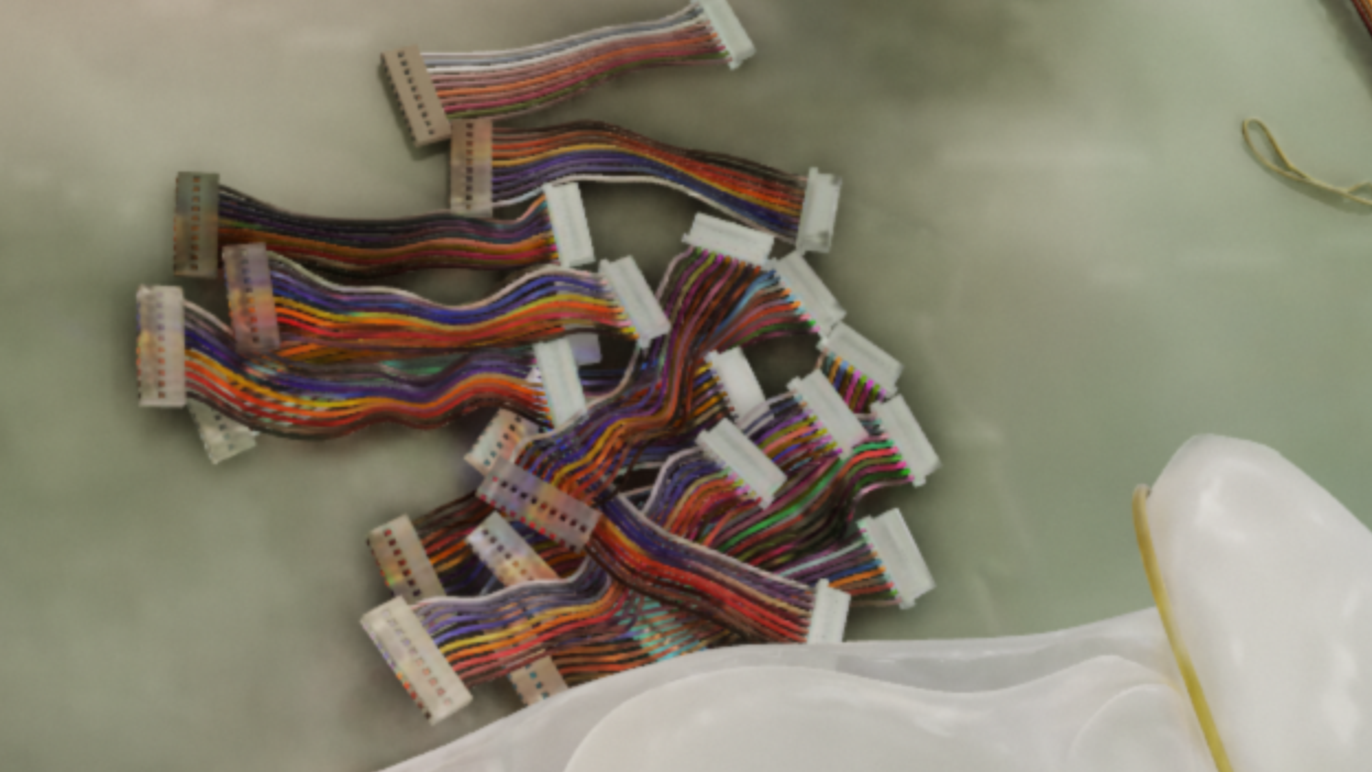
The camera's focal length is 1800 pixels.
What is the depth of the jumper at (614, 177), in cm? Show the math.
Physical size ≈ 10.3 cm
Opposite edges: (450, 159), (837, 202)
Apparent size = √((837 − 450)² + (202 − 159)²) = 389 px
Depth = focal length × physical size ÷ apparent size = 1800 × 10.3 ÷ 389 = 47.7 cm
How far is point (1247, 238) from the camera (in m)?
0.521
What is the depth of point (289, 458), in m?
0.410
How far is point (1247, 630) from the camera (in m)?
0.311
